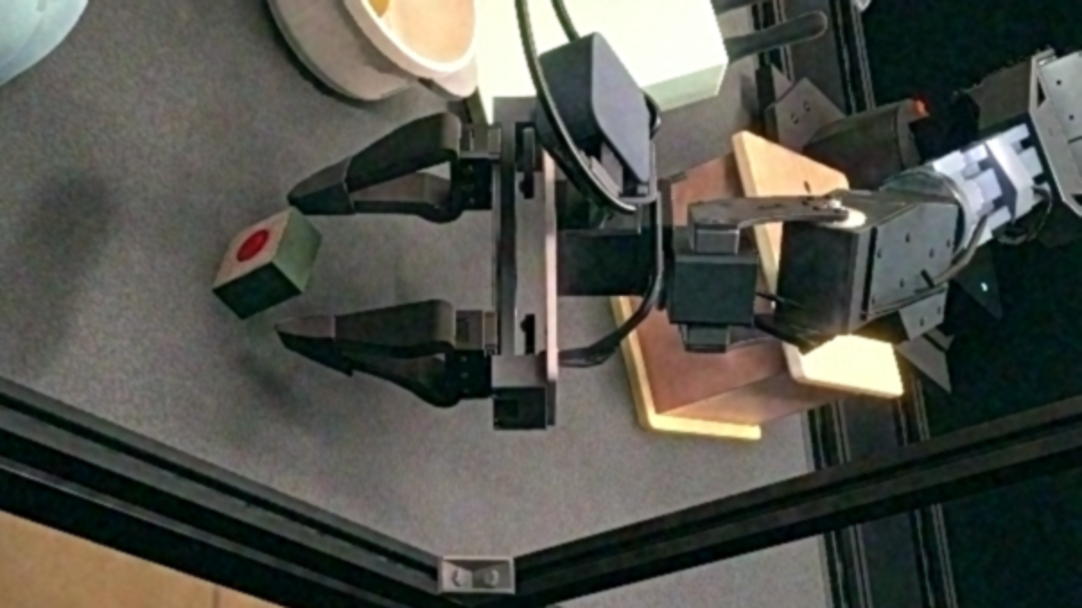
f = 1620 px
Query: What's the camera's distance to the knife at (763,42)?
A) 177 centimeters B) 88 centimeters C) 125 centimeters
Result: B
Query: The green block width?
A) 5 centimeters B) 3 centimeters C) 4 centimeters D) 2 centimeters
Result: A
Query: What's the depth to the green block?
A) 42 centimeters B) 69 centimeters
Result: B
